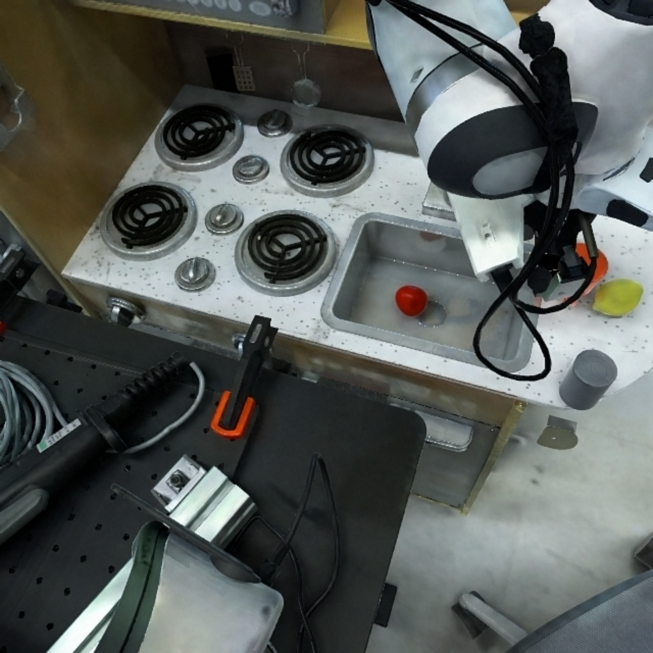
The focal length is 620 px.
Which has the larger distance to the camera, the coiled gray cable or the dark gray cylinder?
The dark gray cylinder

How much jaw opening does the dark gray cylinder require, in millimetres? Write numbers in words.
Forty-four millimetres

